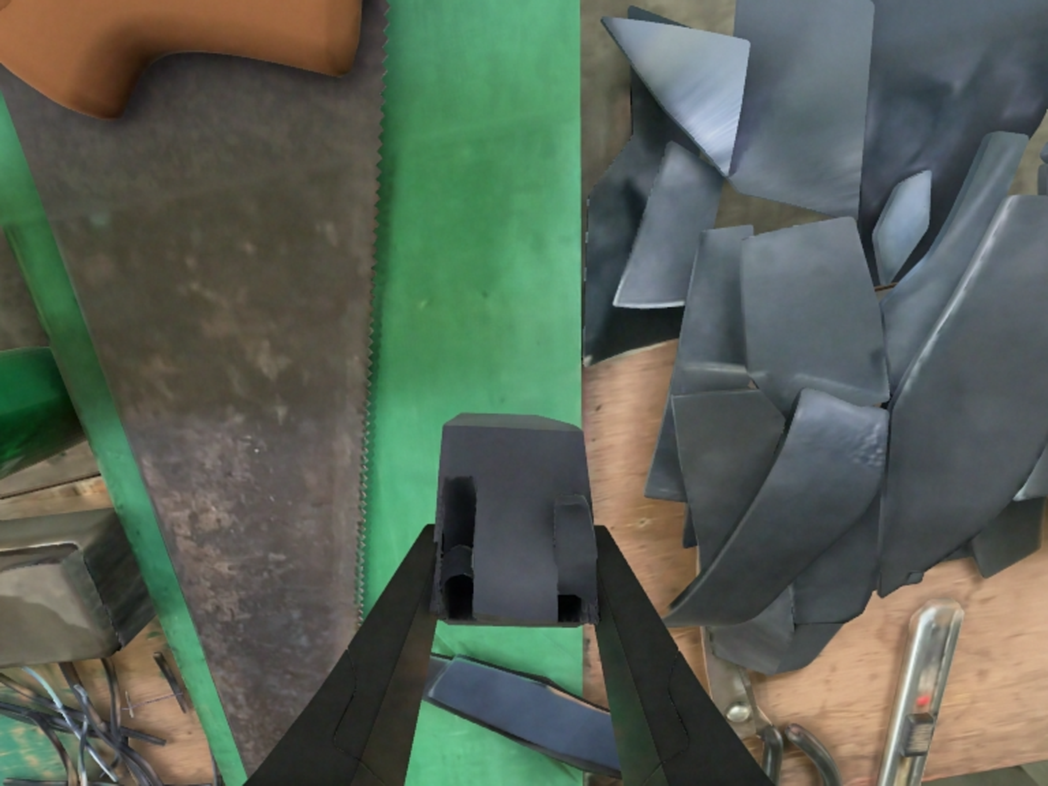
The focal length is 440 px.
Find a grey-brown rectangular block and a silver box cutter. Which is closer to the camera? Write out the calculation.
Grey-brown rectangular block: at (120, 583), depth ≈ 21.5 cm
Silver box cutter: at (923, 669), depth ≈ 25.5 cm
Comparison: 21.5 < 25.5
Closer: grey-brown rectangular block
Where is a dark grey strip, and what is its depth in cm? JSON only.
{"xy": [812, 502], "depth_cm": 15.9}
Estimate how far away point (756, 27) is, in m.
0.147
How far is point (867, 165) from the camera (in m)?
0.150
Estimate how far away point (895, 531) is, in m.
0.165
